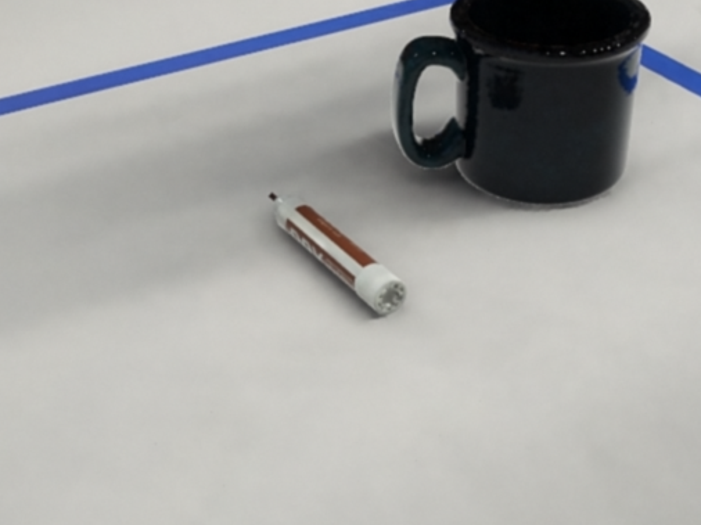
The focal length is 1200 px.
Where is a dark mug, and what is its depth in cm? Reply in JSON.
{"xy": [540, 69], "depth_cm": 59.3}
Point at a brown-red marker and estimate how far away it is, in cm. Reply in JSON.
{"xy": [297, 211], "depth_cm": 60.8}
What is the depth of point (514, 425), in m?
0.493
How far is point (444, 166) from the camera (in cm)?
65.5
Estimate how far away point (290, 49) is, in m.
0.820
